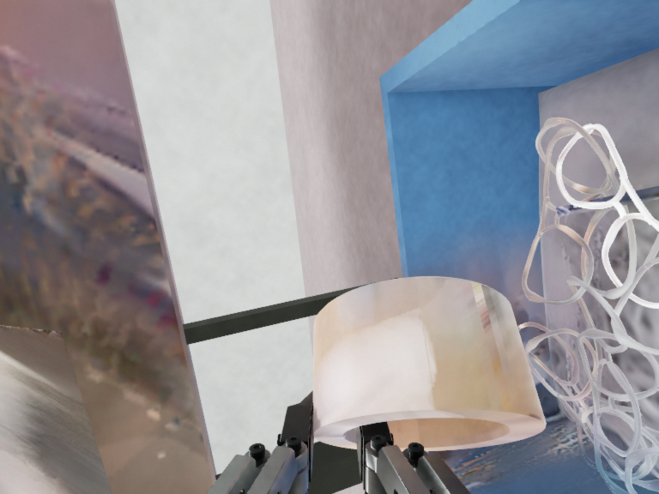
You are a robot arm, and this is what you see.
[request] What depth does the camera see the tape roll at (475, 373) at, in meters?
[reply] 0.138m
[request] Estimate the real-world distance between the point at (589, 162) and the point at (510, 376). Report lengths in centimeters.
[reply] 25.3cm
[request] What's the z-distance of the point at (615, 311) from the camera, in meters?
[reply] 0.254m
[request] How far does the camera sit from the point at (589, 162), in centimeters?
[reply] 31.1cm
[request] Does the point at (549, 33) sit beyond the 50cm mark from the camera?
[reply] no
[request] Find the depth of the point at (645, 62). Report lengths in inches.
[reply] 10.9in
